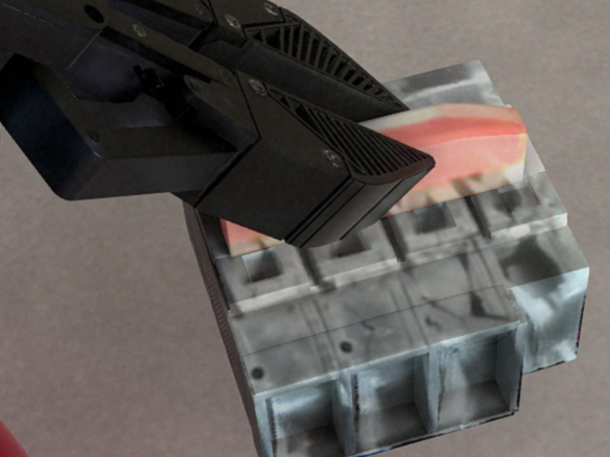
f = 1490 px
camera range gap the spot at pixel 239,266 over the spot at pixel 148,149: 96 mm
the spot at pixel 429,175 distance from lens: 414 mm
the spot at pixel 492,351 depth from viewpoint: 436 mm
